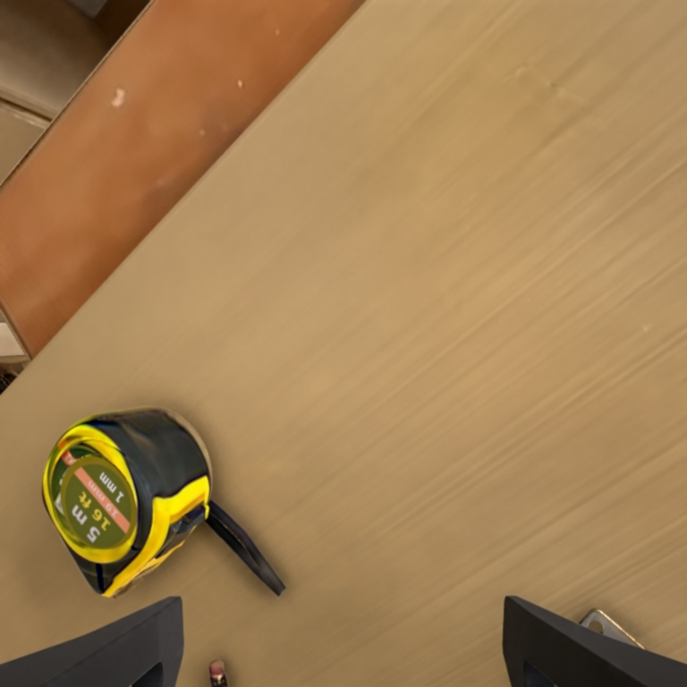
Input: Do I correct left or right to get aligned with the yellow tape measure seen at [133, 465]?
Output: left
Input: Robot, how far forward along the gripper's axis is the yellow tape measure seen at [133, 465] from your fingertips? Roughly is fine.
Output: about 9 centimetres
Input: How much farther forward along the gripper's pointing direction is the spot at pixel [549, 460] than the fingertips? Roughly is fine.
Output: about 8 centimetres
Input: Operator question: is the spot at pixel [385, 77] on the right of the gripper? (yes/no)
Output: yes
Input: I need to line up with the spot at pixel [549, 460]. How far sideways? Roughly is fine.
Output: right by 8 centimetres
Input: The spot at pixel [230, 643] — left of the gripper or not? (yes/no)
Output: yes
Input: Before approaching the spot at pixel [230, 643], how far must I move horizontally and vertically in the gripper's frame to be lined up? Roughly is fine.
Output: left by 5 centimetres / down by 9 centimetres
